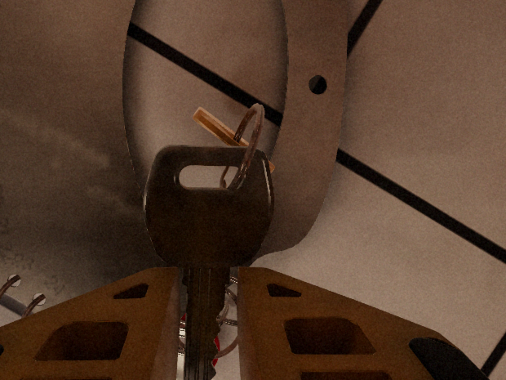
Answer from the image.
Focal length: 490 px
What up/down adjustment of the end effector, in its own frame, centers it on the yellow tag at (205, 121)? Reply in plain English. Should be 24 mm up.
How far in the gripper's pointing direction does the metal key plate at (51, 156) lie beyond the fingertips? Reply in plain English. About 58 mm.
Depth to the yellow tag at (205, 121), please. Reply in plain English. Approximately 103 mm.
Please say if the metal key plate at (51, 156) is on the left or right of the tool. Reply in plain English. Looks like left.
